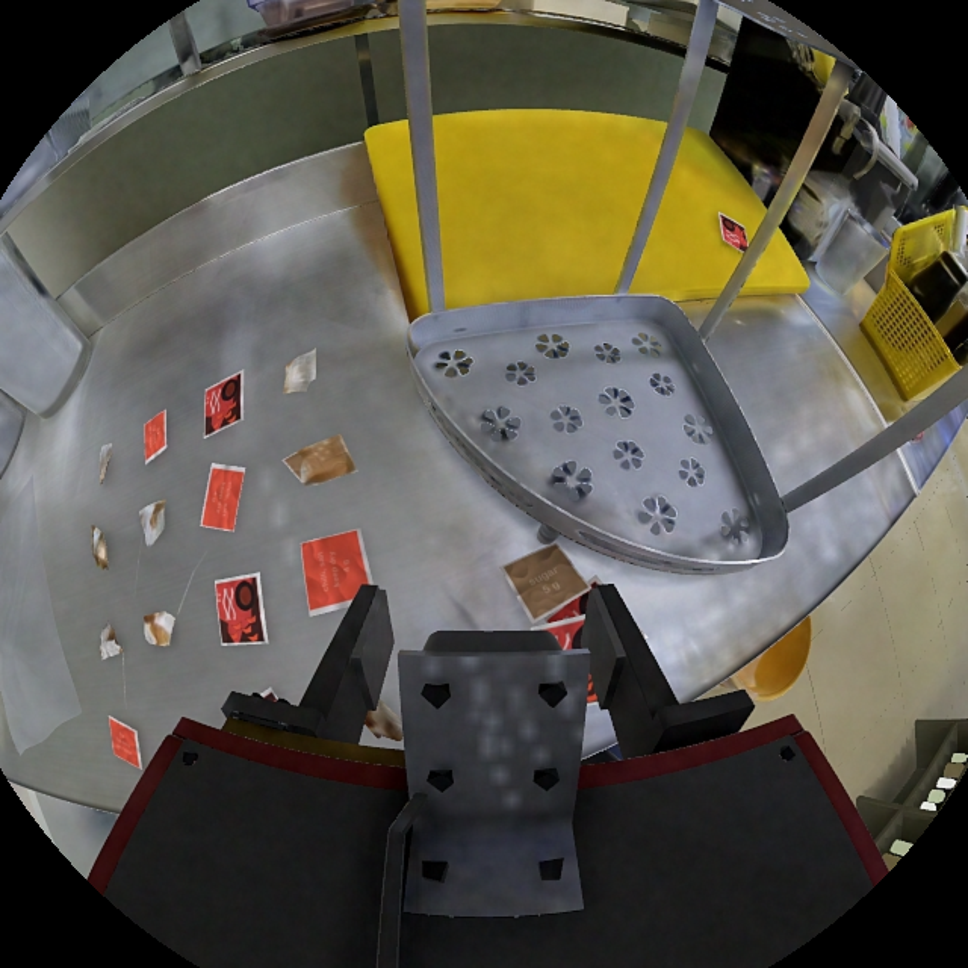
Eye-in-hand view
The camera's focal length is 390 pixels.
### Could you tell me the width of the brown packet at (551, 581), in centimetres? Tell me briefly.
Around 4.4 cm, I'd say.

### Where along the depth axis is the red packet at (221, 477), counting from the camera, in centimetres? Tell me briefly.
27.8 cm or so.

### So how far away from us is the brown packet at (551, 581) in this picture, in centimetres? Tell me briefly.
The camera is 24.9 cm from the brown packet at (551, 581).

